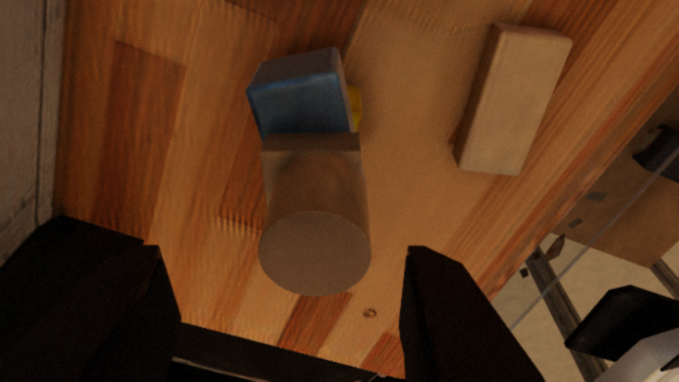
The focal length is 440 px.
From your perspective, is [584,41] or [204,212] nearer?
[584,41]

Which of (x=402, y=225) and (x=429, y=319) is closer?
(x=429, y=319)

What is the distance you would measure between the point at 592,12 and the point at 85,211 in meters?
0.256

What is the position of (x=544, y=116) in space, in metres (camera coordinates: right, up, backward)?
(0.094, 0.034, -0.202)

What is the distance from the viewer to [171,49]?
0.187 meters

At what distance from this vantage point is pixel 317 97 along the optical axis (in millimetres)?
136

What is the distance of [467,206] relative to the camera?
0.230 m

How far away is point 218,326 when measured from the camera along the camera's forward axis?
0.929 feet

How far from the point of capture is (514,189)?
0.736 ft

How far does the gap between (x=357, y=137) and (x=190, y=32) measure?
94 mm

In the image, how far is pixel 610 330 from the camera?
0.975 feet

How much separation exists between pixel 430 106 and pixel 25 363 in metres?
0.172

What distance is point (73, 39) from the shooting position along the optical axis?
185 mm

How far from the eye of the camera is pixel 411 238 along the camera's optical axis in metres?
0.242

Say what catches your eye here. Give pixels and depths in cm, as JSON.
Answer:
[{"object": "plain wooden block", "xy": [508, 118], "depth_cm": 18.6}, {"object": "blue block", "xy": [279, 100], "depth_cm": 13.7}]

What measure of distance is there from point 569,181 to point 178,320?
7.74 inches

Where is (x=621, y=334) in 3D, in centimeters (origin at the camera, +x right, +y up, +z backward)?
(19.0, -9.7, -30.0)

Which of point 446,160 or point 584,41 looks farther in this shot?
point 446,160
